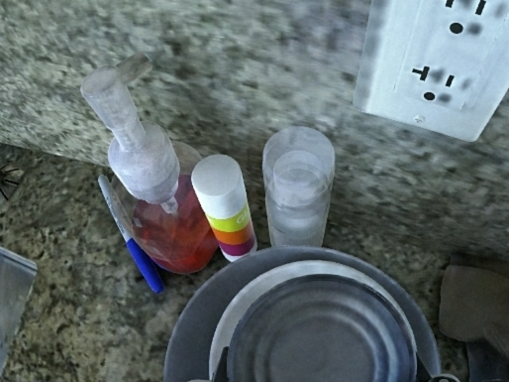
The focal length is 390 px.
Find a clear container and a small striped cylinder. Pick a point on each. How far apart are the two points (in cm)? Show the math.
Clear container: pixel (297, 202), depth ~ 22.2 cm
Small striped cylinder: pixel (238, 241), depth ~ 27.9 cm
Difference across the image ~ 4.8 cm
Depth difference = 27.9 - 22.2 = 5.7 cm
Straight-line distance = sqrt(difference across the image**2 + depth difference**2) = sqrt(4.8**2 + 5.7**2) = 7.5 cm
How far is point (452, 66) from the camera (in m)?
0.145
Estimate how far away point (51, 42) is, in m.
0.201
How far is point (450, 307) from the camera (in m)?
0.284
